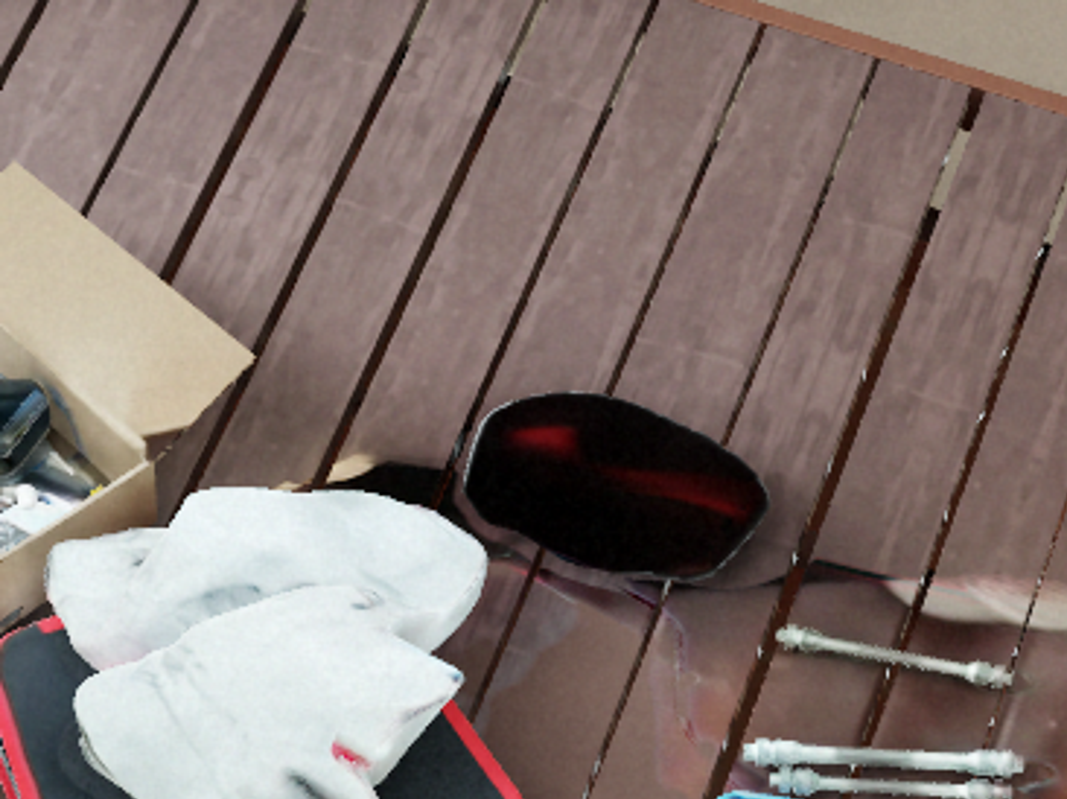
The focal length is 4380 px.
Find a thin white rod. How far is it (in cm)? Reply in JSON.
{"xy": [963, 762], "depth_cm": 251.3}
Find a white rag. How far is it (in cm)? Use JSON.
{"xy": [255, 607], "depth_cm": 235.6}
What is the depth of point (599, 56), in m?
2.79
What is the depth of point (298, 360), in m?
2.64
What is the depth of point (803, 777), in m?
2.50
